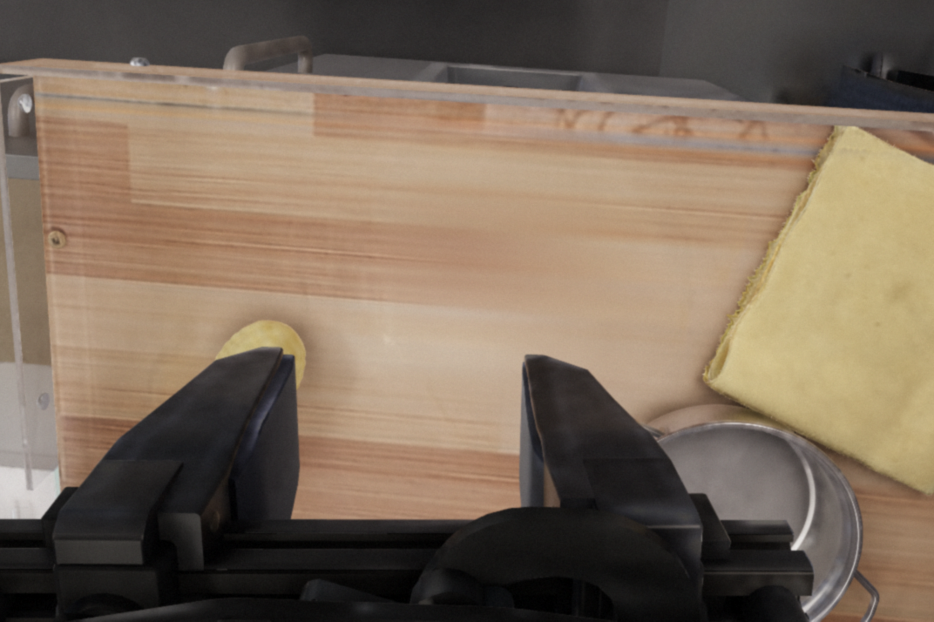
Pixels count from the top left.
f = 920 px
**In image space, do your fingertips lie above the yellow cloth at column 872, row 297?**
No.

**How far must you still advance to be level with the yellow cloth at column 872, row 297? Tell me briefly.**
About 0.19 m.

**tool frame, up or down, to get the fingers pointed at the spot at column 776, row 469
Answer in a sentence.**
Shift down.

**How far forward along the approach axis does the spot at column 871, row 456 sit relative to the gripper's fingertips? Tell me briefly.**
0.18 m along the approach axis.

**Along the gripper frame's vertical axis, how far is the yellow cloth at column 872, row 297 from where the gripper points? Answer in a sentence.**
You'd move 0.04 m down.

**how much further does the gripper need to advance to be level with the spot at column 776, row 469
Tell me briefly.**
The spot at column 776, row 469: 0.19 m.

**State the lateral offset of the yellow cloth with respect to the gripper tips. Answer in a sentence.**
My estimate is 0.16 m right.

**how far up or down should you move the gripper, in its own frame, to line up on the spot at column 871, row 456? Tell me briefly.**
About 0.10 m down.

